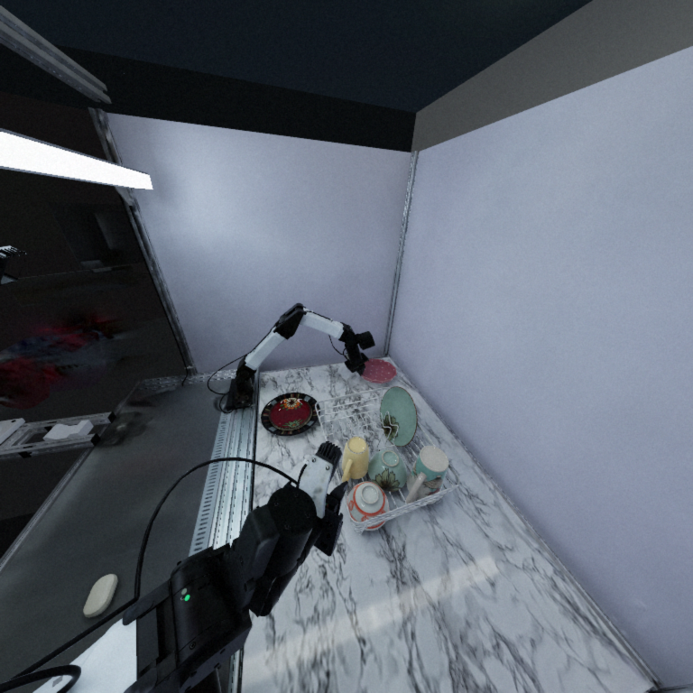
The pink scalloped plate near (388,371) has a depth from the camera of 1.184 m.
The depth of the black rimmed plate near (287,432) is 0.820 m.
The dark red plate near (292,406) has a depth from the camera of 0.946 m.
